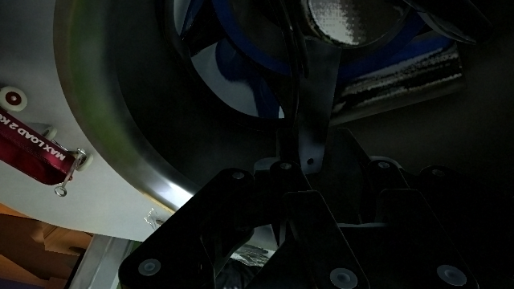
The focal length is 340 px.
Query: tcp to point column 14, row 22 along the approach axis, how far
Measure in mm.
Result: 94 mm
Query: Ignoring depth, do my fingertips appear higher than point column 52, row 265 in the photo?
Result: yes
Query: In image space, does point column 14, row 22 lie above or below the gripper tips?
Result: above
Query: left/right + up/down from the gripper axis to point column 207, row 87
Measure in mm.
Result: 53 mm to the left and 26 mm up
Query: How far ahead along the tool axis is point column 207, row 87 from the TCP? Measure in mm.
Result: 15 mm
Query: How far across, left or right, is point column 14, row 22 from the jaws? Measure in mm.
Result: 189 mm to the left
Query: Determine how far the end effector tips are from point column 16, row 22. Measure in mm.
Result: 216 mm
